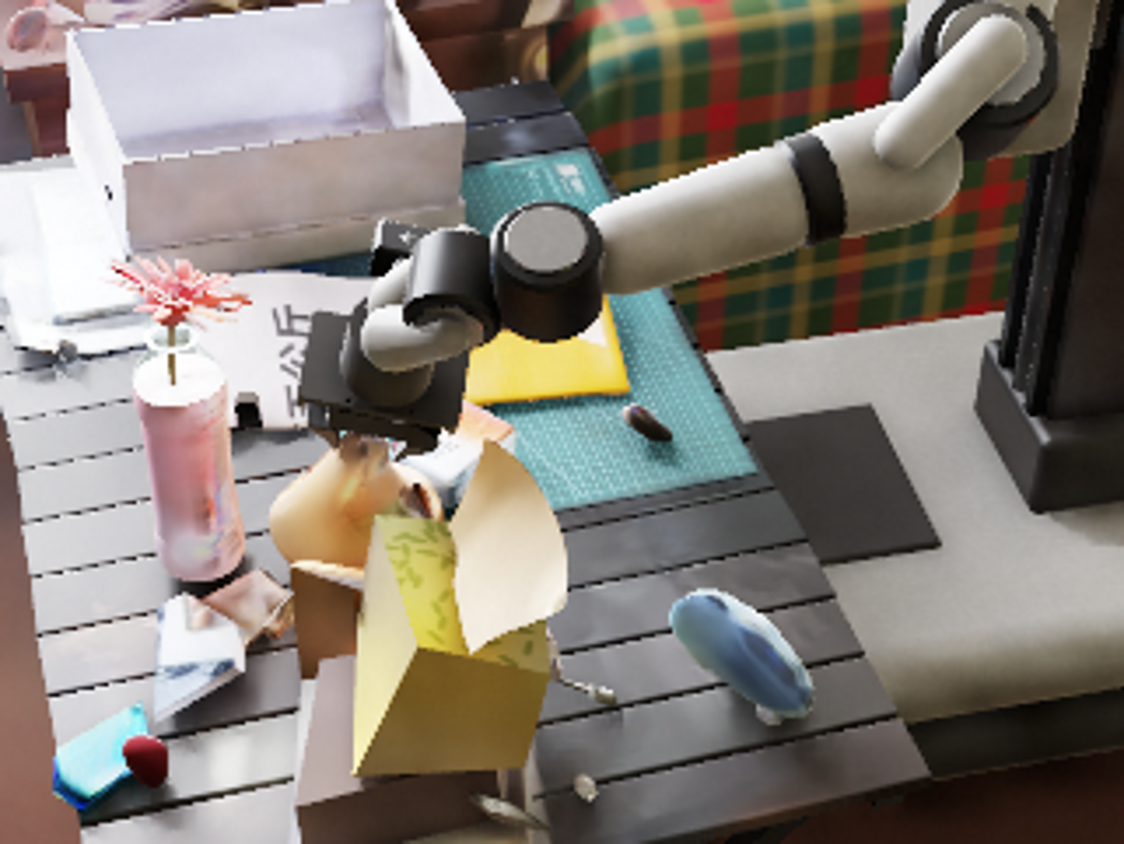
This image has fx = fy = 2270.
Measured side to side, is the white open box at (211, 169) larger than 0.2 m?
Yes
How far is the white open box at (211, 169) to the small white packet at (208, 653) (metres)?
0.44 m
